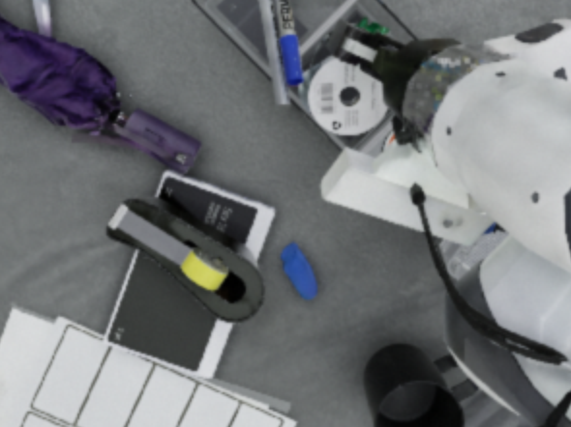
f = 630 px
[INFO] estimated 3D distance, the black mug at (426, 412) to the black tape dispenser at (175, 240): 12.4 inches
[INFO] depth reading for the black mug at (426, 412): 26.4 inches
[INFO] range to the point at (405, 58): 17.6 inches
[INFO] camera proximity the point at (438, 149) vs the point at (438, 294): the point at (438, 149)
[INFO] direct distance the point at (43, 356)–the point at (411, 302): 15.6 inches
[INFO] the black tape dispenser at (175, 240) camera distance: 23.5 inches
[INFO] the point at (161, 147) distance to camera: 24.2 inches
